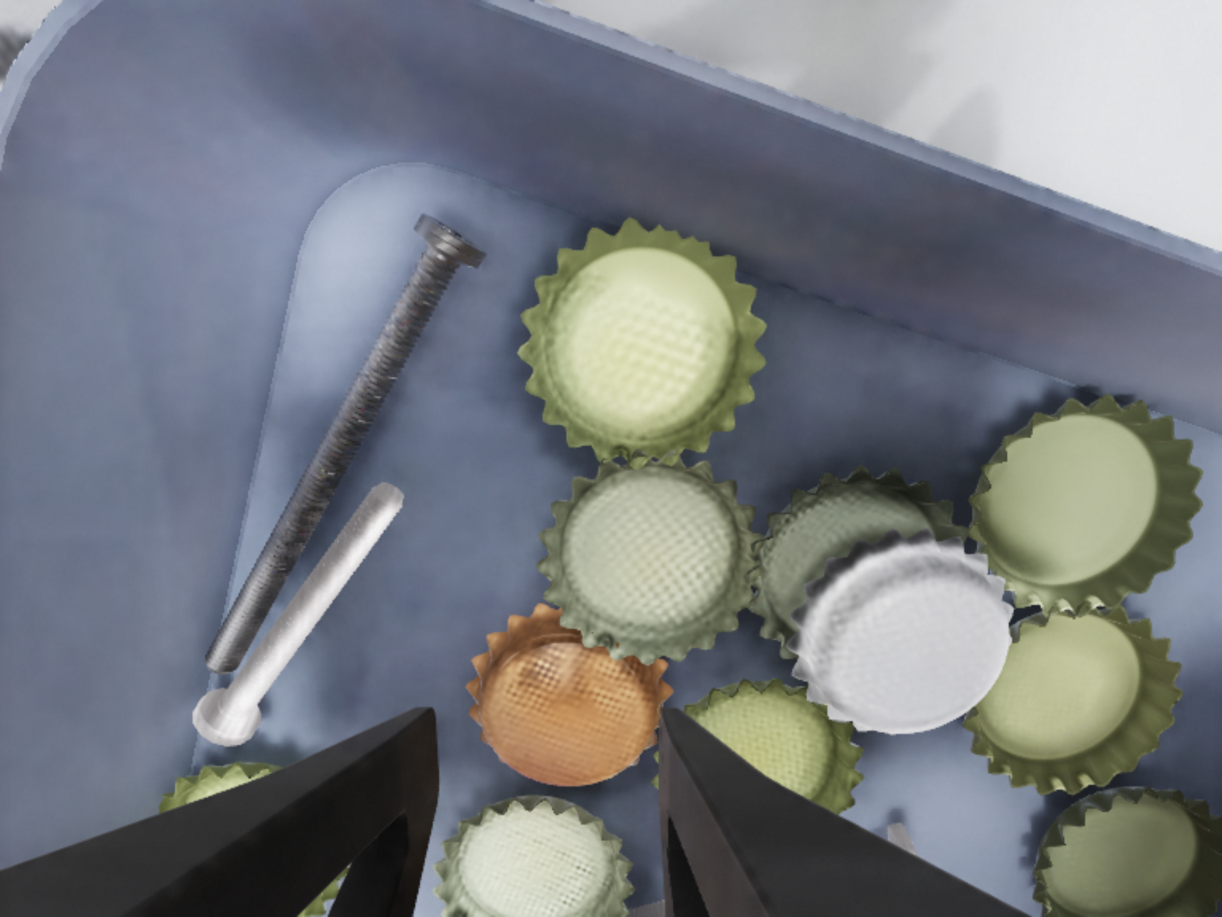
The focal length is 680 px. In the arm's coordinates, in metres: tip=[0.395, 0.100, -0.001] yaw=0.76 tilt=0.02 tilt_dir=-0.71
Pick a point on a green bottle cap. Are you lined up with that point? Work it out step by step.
Green bottle cap: at (1105, 460)
Going straight down, the gripper lands at: (550, 731)
Error right in the image ≈ 0.080 m
Error up in the image ≈ 0.040 m
Image right, in the arm's axes = (cos(yaw), sin(yaw)) = (cos(0.76), sin(0.76)) = (0.725, 0.689)
Image up, in the arm's axes = (-sin(yaw), cos(yaw)) = (-0.689, 0.725)
Move = error right × image right + error up × image up = 0.080 × (0.725, 0.689) + 0.040 × (-0.689, 0.725) = (0.030, 0.084) m
New position = tip + move = (0.395, 0.100) + (0.030, 0.084) = (0.425, 0.184) m
Distance to move = √(0.030² + 0.084²) = 0.089 m
Lined up (within 0.02 m)? 0.089 ≥ 0.02, so no
